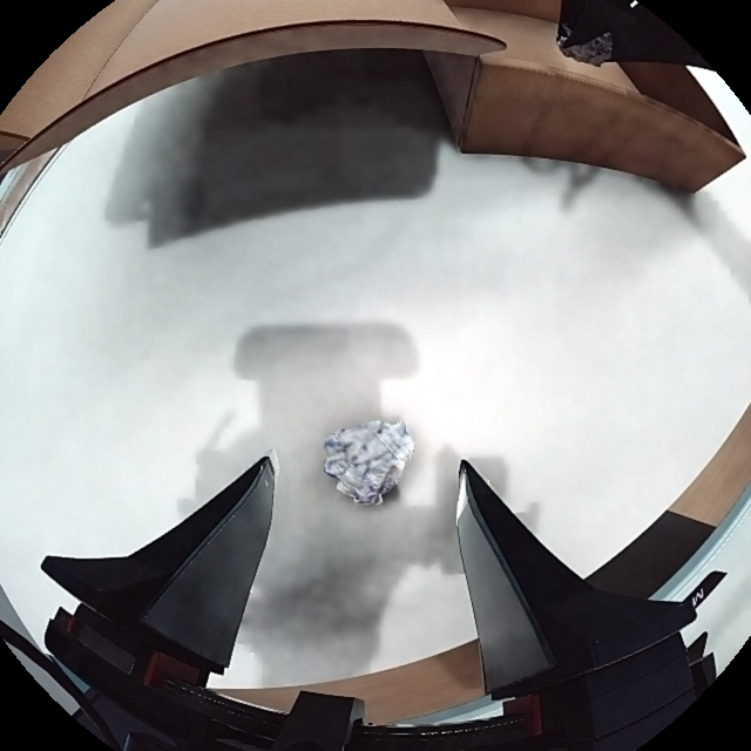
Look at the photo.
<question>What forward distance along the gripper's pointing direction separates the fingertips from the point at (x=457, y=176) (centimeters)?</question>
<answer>8.5 cm</answer>
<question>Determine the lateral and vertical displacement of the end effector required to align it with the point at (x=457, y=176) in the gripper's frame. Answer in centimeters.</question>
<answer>Right 3.8 cm; up 10.2 cm</answer>
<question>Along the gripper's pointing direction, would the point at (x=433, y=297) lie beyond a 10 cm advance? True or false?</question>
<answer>False</answer>
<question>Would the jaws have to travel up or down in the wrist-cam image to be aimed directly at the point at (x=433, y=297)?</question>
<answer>Up</answer>
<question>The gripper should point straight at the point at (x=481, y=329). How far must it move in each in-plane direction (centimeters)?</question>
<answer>Right 4.6 cm; up 3.6 cm</answer>
